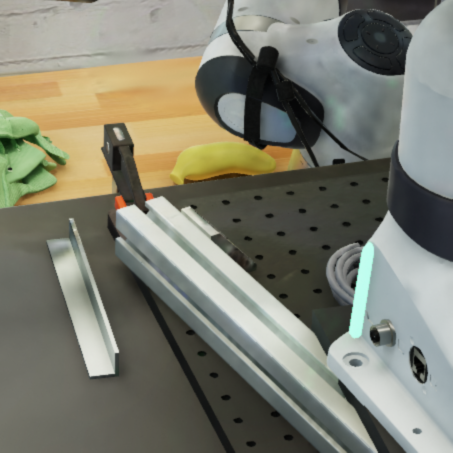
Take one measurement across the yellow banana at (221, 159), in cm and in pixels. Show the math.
Physical span ≈ 8.6 cm
Edges: (175, 166), (267, 154)
Span in the image = √((267 - 175)² + (166 - 154)²) = 93 px
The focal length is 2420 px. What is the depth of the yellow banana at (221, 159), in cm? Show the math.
Depth = focal length × physical span / span in the image = 2420 × 8.6 / 93 = 223.8 cm
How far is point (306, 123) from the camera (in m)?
1.955
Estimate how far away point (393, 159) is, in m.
1.477
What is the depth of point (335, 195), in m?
1.802
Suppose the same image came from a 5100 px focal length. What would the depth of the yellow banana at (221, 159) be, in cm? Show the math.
Depth = focal length × physical span / span in the image = 5100 × 8.6 / 93 = 471.6 cm
